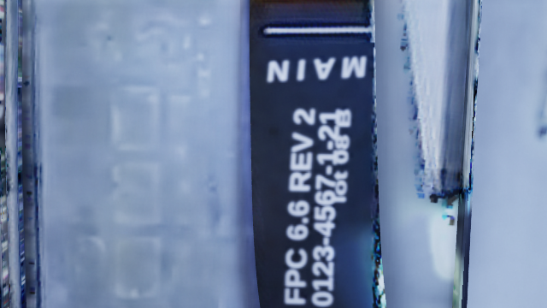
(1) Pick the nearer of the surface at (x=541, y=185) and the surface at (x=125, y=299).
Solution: The surface at (x=125, y=299) is nearer the lens.
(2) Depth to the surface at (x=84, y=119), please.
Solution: 10.0cm.
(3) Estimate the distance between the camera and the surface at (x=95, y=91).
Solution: Roughly 9.9cm.
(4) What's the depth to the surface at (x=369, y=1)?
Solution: About 9.4cm.
